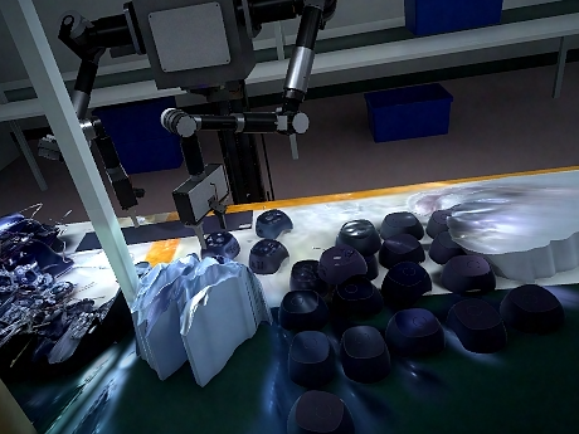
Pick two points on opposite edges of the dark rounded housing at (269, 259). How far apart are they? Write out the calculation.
Physical span: about 8.2 cm
Endpoints: (253, 246), (279, 267)
Span in the image = sqrt((279 - 253)^2 + (267 - 246)^2) = 33 px
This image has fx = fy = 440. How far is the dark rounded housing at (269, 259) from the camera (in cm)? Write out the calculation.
Distance from the camera = focal length * physical span / span in the image = 440 * 8.2 / 33 = 109.3 cm
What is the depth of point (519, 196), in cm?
102.6
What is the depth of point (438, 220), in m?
1.038
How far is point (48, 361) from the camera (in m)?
0.863
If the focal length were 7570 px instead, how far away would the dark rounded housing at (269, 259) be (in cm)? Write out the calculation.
Distance from the camera = focal length * physical span / span in the image = 7570 * 8.2 / 33 = 1881.0 cm
